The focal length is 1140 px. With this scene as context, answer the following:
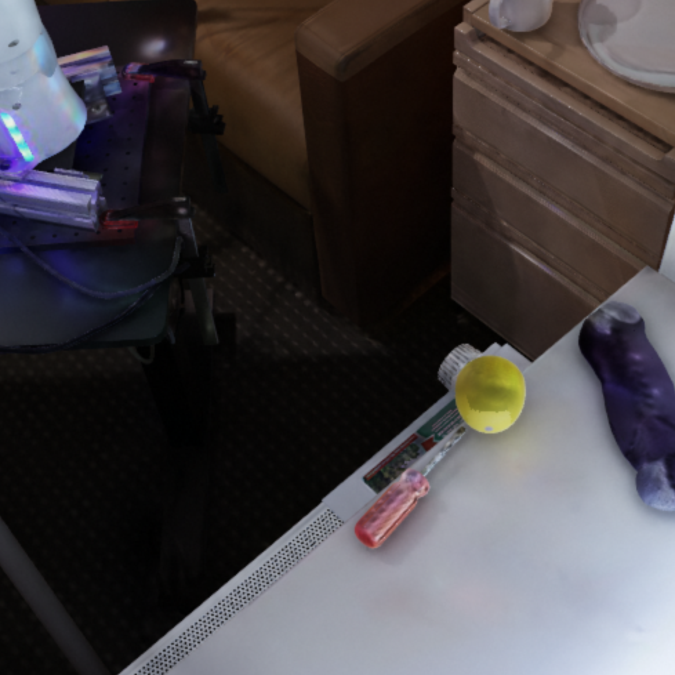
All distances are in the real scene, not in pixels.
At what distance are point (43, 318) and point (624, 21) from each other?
85.2 cm

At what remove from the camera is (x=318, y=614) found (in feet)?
3.297

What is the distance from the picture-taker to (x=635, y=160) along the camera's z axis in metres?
1.445

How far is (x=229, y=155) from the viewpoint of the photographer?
6.710ft

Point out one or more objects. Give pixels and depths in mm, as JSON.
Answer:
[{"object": "red screwdriver", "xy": [383, 526], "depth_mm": 1022}, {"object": "dark purple sock", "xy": [645, 428], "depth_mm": 1071}]

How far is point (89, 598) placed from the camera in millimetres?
1873

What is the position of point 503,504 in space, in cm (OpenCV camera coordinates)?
(15.3, 15.3, 105.7)

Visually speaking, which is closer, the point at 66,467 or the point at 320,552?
the point at 320,552

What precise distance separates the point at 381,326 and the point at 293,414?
9.75 inches

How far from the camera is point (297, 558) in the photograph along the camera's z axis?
122.8 centimetres

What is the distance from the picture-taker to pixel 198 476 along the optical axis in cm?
189.9

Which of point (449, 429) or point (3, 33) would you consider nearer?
point (3, 33)

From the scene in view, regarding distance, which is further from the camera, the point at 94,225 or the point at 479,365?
the point at 94,225

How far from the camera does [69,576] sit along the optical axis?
6.226ft

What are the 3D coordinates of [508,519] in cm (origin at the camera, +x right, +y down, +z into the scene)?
(15.6, 16.6, 104.8)

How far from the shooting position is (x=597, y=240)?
1.612 m

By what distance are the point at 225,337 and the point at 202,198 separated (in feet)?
1.010

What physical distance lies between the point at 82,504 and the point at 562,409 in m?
1.101
